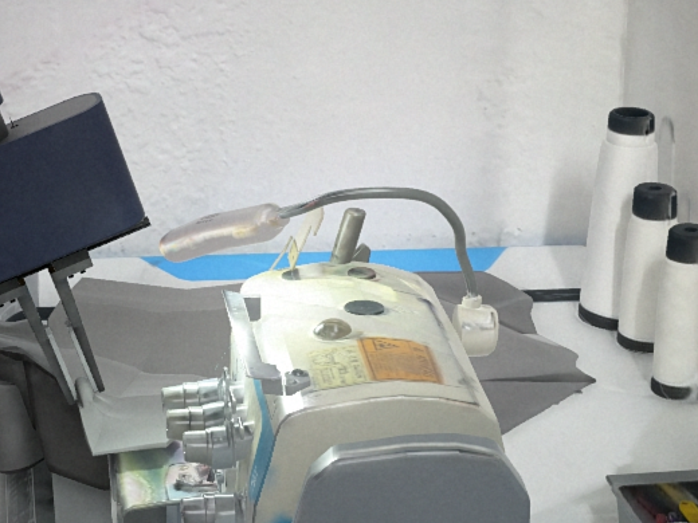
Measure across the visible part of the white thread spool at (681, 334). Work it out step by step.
Real span ≈ 13.6 cm
Edges: (680, 400), (685, 222)
Apparent span = √((685 - 680)² + (400 - 222)²) = 178 px
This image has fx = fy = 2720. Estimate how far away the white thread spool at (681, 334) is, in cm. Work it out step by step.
Depth = focal length · real span / apparent span = 2720 · 13.6 / 178 = 207.8 cm
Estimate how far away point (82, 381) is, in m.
1.76
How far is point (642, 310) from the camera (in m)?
2.15
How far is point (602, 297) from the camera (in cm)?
220.0
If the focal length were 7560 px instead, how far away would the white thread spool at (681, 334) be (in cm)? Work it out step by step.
Depth = focal length · real span / apparent span = 7560 · 13.6 / 178 = 577.6 cm
